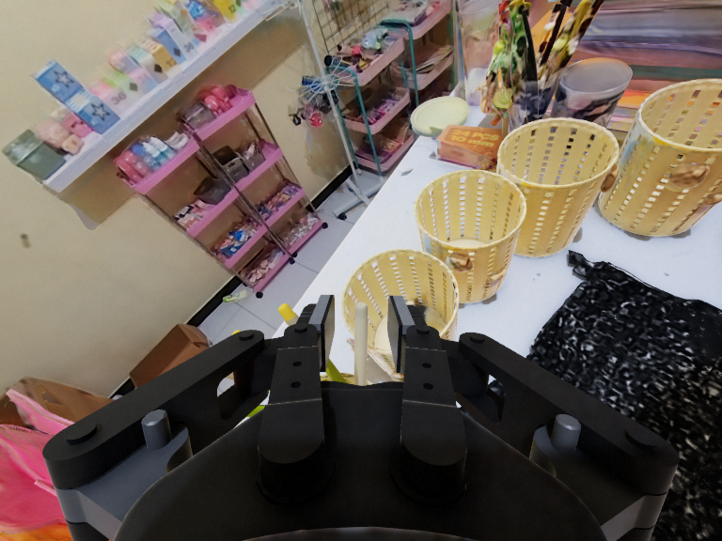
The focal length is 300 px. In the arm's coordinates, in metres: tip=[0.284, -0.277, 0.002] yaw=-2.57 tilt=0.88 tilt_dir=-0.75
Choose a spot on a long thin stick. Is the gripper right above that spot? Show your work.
Long thin stick: at (358, 338)
Going straight down, the gripper lands at: (384, 350)
Offset right in the picture ~ -0.007 m
Offset up in the picture ~ -0.004 m
Picture right, in the arm's axes = (cos(yaw), sin(yaw)) = (cos(-2.57), sin(-2.57)) = (-0.841, -0.541)
Picture up, in the arm's axes = (-sin(yaw), cos(yaw)) = (0.541, -0.841)
Move = offset right * picture right + offset up * picture up = -0.007 * (-0.841, -0.541) + (-0.004) * (0.541, -0.841) = (0.004, 0.007) m
New position = tip + move = (0.284, -0.277) + (0.004, 0.007) = (0.288, -0.270) m
Distance to move = sqrt(0.004**2 + 0.007**2) = 0.008 m
Lined up (within 0.02 m)? 0.008 < 0.02, so yes
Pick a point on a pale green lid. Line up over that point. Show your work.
Pale green lid: at (442, 108)
Going straight down, the gripper lands at: (384, 350)
Offset right in the picture ~ 0.085 m
Offset up in the picture ~ 0.402 m
Picture right, in the arm's axes = (cos(yaw), sin(yaw)) = (cos(-2.57), sin(-2.57)) = (-0.841, -0.541)
Picture up, in the arm's axes = (-sin(yaw), cos(yaw)) = (0.541, -0.841)
Move = offset right * picture right + offset up * picture up = 0.085 * (-0.841, -0.541) + 0.402 * (0.541, -0.841) = (0.146, -0.384) m
New position = tip + move = (0.284, -0.277) + (0.146, -0.384) = (0.430, -0.661) m
Distance to move = sqrt(0.146**2 + (-0.384)**2) = 0.411 m
Lined up before moving (within 0.02 m)? 0.411 >= 0.02, so no
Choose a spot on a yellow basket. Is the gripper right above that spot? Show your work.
Yellow basket: at (546, 222)
Going straight down, the gripper lands at: (384, 350)
Offset right in the picture ~ 0.138 m
Offset up in the picture ~ 0.115 m
Picture right, in the arm's axes = (cos(yaw), sin(yaw)) = (cos(-2.57), sin(-2.57)) = (-0.841, -0.541)
Picture up, in the arm's axes = (-sin(yaw), cos(yaw)) = (0.541, -0.841)
Move = offset right * picture right + offset up * picture up = 0.138 * (-0.841, -0.541) + 0.115 * (0.541, -0.841) = (-0.054, -0.171) m
New position = tip + move = (0.284, -0.277) + (-0.054, -0.171) = (0.230, -0.448) m
Distance to move = sqrt((-0.054)**2 + (-0.171)**2) = 0.179 m
Lined up (within 0.02 m)? 0.179 >= 0.02, so no
